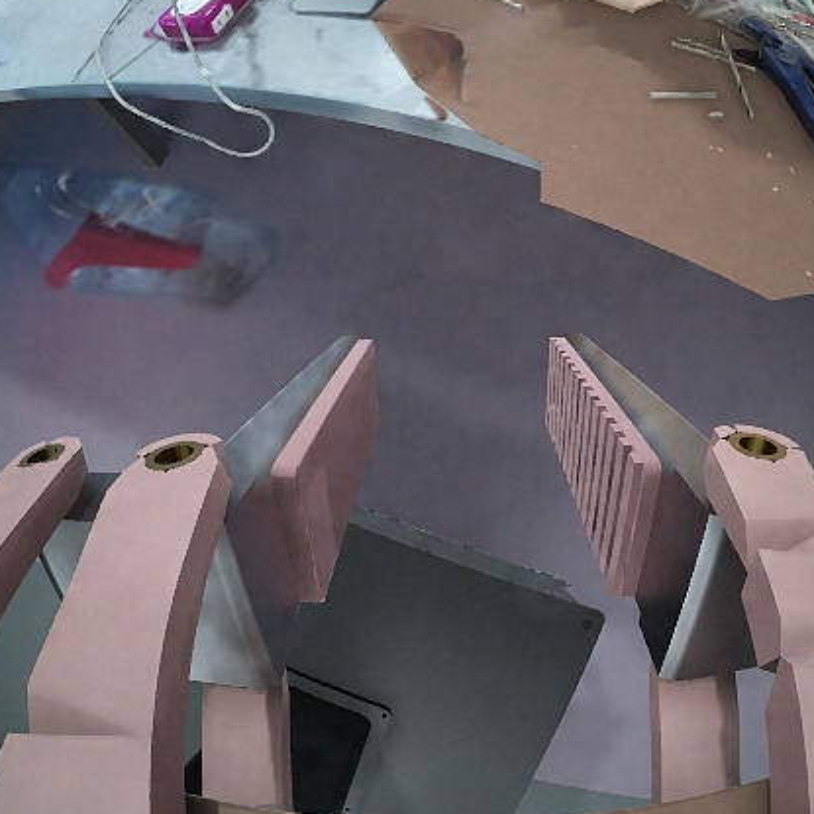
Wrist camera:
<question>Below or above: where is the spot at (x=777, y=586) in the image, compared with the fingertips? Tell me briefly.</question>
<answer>In the image, the spot at (x=777, y=586) is below the fingertips.</answer>
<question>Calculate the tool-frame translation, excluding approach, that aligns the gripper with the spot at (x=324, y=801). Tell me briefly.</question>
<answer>It's 4.5 inches to the left and 15.6 inches down.</answer>
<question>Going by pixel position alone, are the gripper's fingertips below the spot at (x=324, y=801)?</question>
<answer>No.</answer>
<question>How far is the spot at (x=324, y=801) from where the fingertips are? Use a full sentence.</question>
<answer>The distance separating the spot at (x=324, y=801) from the fingertips is 16.7 inches.</answer>
